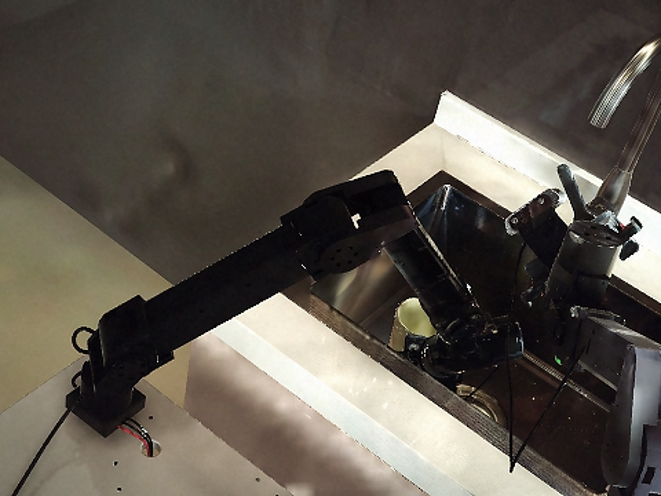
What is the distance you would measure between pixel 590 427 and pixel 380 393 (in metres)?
0.46

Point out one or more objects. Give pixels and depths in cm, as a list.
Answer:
- faucet (614, 90): 126.0 cm

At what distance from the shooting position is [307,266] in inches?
45.91

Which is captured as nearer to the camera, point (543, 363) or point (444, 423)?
point (444, 423)

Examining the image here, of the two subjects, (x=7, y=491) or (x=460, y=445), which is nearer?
(x=7, y=491)

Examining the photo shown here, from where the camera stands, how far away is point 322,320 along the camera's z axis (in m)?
1.37

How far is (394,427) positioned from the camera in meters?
1.27

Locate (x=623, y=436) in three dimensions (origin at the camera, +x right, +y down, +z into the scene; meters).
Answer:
(0.241, 0.155, 0.872)

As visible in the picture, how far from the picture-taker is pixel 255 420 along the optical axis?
1446 mm

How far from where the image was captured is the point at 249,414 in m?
1.45

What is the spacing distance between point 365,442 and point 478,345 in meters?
0.20

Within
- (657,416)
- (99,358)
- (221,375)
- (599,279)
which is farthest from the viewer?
(221,375)

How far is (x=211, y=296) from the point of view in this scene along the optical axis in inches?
45.60

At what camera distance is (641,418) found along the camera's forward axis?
86.3cm

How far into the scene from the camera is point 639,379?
0.87m

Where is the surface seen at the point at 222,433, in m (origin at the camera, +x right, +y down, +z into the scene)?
(-0.155, 0.266, 1.516)

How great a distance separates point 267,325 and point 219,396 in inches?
7.04

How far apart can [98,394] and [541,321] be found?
74.3cm
